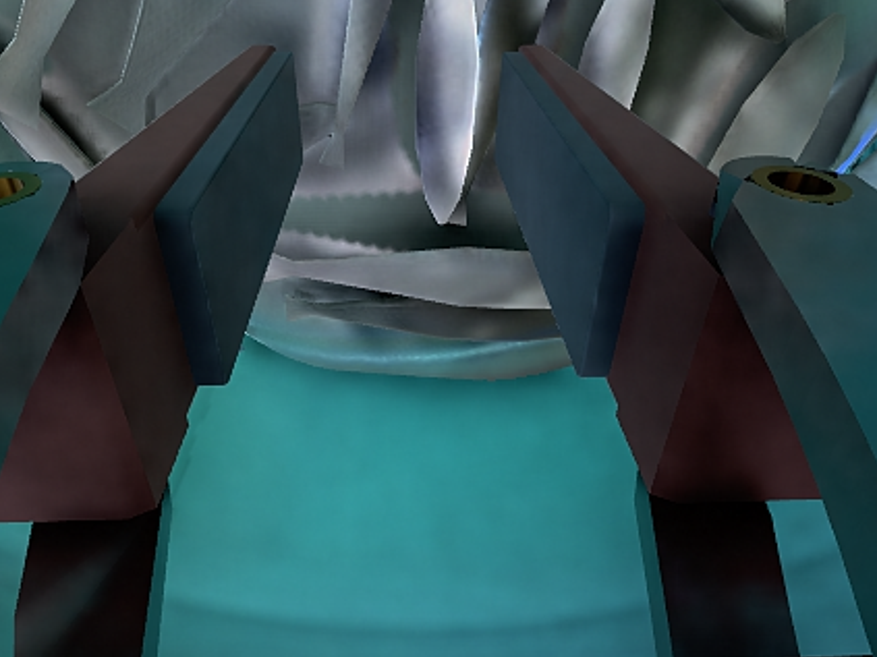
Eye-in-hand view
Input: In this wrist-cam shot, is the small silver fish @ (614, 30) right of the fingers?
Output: yes
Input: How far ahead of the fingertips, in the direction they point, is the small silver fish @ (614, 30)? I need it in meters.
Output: 0.013m
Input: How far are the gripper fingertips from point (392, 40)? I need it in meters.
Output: 0.026m
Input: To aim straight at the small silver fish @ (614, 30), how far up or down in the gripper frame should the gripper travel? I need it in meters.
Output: 0.010m up
